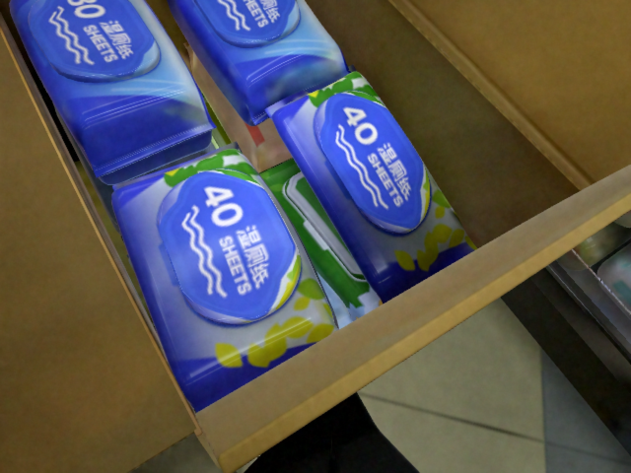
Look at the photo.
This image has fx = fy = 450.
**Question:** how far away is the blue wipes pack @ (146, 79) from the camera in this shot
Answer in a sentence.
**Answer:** The picture puts the blue wipes pack @ (146, 79) at a depth of 12.4 inches.

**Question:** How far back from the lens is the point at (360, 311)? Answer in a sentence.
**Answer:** Seen from the camera, the point at (360, 311) lies at a depth of 13.5 inches.

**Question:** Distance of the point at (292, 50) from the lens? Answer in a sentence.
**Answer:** In camera coordinates, the point at (292, 50) has a depth of 14.4 inches.

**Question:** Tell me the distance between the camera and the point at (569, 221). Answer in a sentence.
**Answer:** The distance between the lens and the point at (569, 221) is 3.7 inches.

